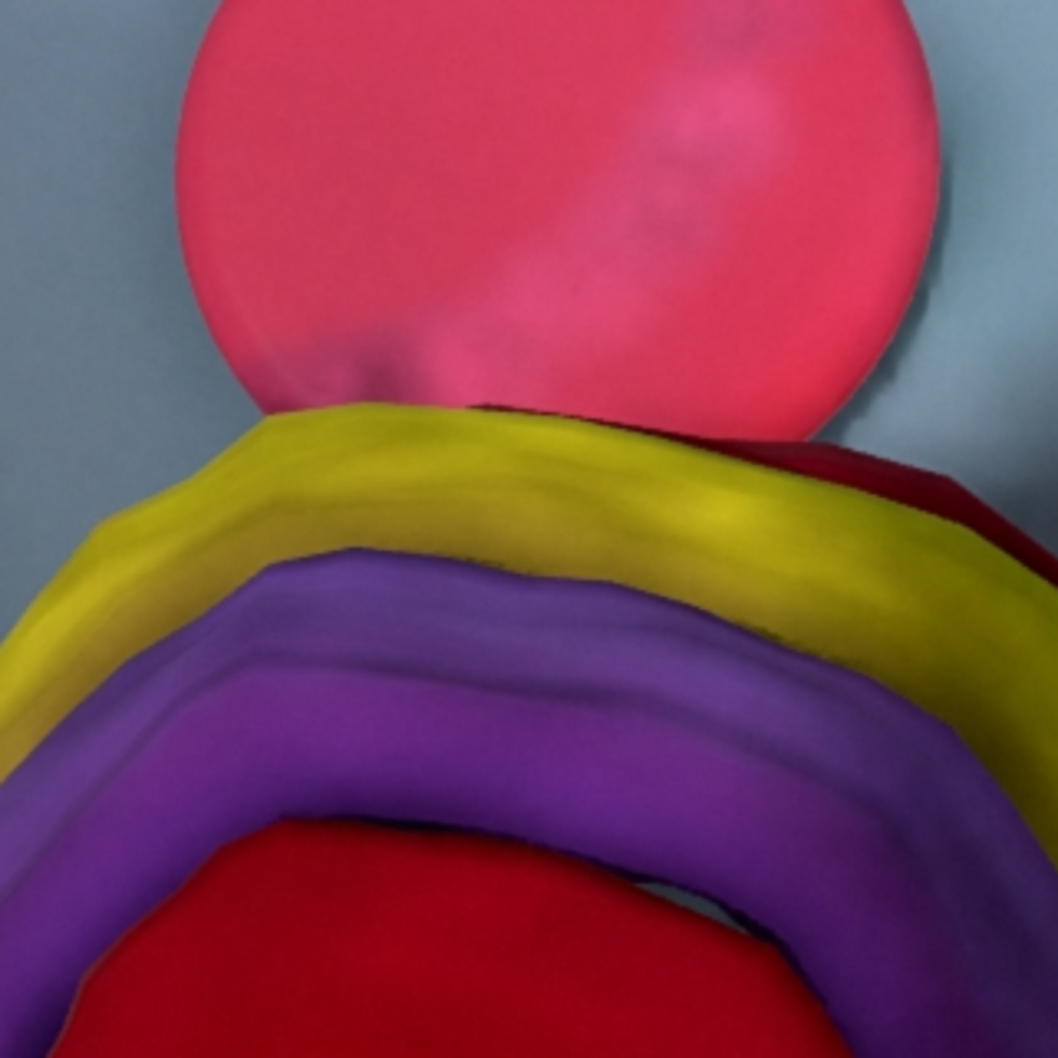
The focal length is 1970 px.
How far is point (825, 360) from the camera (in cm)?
17.5
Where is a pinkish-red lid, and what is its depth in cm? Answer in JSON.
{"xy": [627, 130], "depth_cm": 18.0}
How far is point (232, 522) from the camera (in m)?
0.09
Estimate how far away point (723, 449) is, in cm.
10.1
